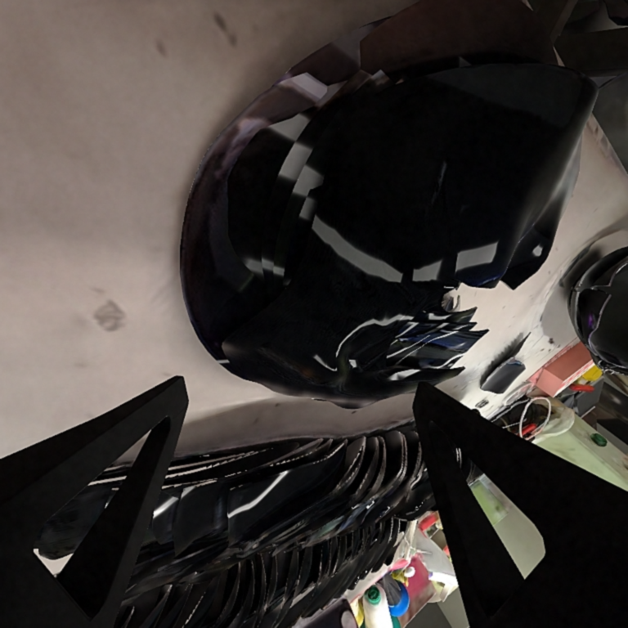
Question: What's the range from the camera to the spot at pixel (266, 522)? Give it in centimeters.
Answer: The spot at pixel (266, 522) has a depth from the camera of 22.5 cm.

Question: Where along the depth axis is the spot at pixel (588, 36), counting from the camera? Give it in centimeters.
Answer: In this image, the depth of the spot at pixel (588, 36) is roughly 74.9 cm.

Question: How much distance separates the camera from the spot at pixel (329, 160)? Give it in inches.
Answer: Looking through the camera, the spot at pixel (329, 160) is about 3.9 in away.

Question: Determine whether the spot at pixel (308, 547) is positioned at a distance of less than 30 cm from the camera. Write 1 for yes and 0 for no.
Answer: 0

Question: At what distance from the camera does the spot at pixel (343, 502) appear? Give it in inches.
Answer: In this image, the depth of the spot at pixel (343, 502) is roughly 12.2 in.

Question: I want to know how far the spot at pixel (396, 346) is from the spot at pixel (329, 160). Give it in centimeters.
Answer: In the real scene, the spot at pixel (396, 346) and the spot at pixel (329, 160) are separated by 11.5 cm, point to point.

